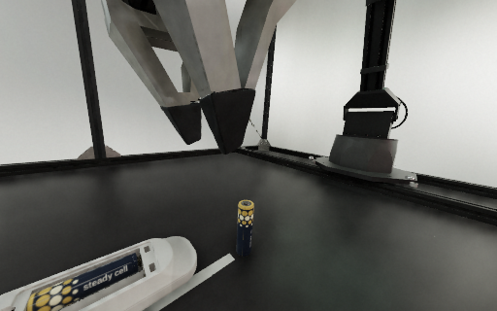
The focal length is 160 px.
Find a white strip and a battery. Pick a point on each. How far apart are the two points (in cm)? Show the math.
White strip: pixel (200, 279), depth ≈ 12.1 cm
Battery: pixel (244, 215), depth ≈ 13.5 cm
Gap in the image plane ≈ 5.6 cm
Depth gap = 13.5 - 12.1 = 1.4 cm
Straight-line distance = √(gap in the image plane² + depth gap²) = √(5.6² + 1.4²) = 5.8 cm
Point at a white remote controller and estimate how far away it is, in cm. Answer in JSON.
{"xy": [159, 275], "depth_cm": 10.4}
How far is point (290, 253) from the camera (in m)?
0.151
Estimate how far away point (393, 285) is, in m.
0.125
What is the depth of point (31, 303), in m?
0.086
